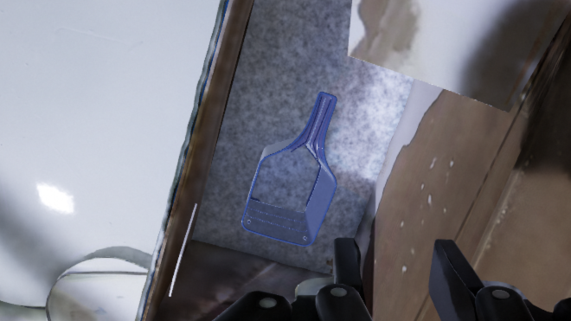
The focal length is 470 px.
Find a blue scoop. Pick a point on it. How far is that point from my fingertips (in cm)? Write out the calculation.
Where the fingertips would meet: pixel (390, 261), depth ≈ 17.0 cm
Blue scoop: pixel (322, 189), depth ≈ 42.4 cm
Ahead = object depth − fingertip depth = 42.4 − 17.0 = 25.4 cm
Right of the fingertips ≈ -2.6 cm
Down from the fingertips ≈ -3.6 cm
Distance = √(ahead² + right² + down²) = √(25.4² + (-2.6)² + (-3.6)²) = 25.8 cm
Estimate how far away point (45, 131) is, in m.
0.451
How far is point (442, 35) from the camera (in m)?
0.203
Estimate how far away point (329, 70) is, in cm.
41.7
